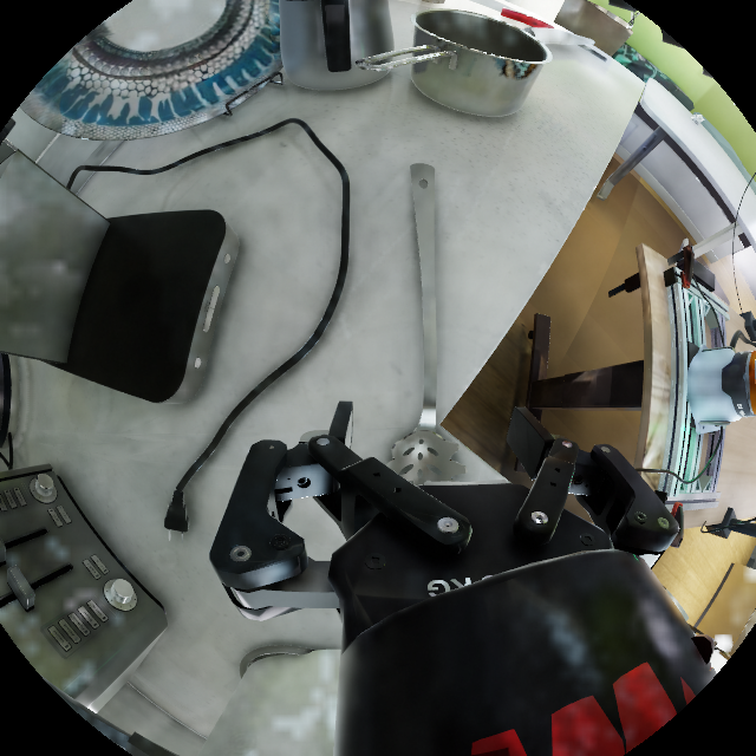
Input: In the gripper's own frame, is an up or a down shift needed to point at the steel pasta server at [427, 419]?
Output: down
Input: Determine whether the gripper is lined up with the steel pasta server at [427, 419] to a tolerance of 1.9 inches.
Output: yes
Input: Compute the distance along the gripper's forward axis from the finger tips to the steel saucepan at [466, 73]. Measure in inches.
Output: approx. 6.1 inches
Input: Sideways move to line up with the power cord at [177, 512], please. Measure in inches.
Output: 8.0 inches left
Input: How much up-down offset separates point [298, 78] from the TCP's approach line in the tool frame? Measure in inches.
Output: 13.8 inches up
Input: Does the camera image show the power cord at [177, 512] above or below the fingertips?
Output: below
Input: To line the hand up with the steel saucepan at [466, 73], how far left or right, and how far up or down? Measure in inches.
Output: 2.6 inches right; 12.3 inches up
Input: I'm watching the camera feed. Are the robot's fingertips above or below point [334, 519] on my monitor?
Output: above
